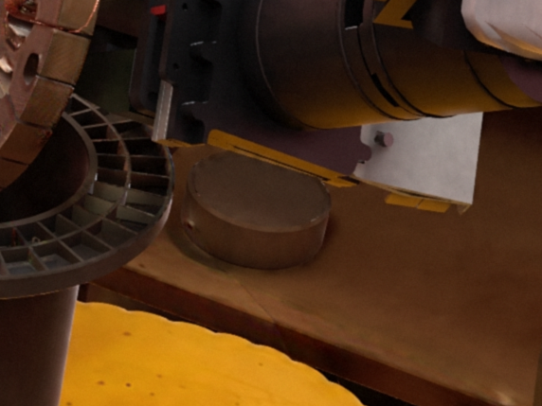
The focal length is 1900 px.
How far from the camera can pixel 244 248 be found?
1.038 m

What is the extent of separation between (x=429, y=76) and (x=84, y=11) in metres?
0.112

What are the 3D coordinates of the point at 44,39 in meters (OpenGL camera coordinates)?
(-0.071, 0.052, -0.596)

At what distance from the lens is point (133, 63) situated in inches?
24.20

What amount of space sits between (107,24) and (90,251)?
3.28 inches

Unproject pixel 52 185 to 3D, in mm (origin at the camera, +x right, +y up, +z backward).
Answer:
(-82, 7, -717)

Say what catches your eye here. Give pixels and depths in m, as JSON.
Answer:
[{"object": "round tin", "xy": [219, 202], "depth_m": 1.048}]

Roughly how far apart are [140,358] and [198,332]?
39 mm

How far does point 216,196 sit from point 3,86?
43.7 cm

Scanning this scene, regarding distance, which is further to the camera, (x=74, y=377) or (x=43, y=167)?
(x=74, y=377)

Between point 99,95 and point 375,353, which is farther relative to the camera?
point 375,353

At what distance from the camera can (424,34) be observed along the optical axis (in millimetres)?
496

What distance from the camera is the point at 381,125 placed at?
665mm

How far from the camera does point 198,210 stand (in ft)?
3.426

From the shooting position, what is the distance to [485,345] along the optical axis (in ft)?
3.369

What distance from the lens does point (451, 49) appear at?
21.84 inches

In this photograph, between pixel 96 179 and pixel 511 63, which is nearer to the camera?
pixel 511 63

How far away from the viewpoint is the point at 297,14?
59.7 cm
